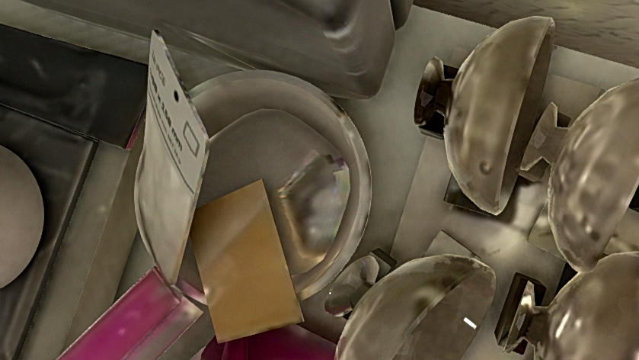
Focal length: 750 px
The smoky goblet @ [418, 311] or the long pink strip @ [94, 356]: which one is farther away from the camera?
It would be the long pink strip.
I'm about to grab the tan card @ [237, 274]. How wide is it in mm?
44 mm or so.
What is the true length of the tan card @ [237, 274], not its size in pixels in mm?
Looks like 69 mm.
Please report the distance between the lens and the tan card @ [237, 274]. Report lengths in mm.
Maybe 374 mm.
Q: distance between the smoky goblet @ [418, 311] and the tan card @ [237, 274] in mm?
Estimated: 105 mm.
